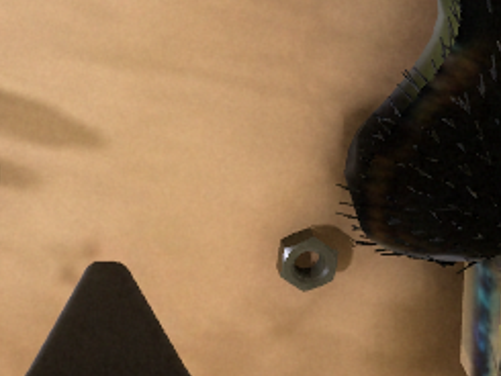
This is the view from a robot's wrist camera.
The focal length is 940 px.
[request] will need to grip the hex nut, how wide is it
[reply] 1.1 cm
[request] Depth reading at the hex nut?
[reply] 17.2 cm
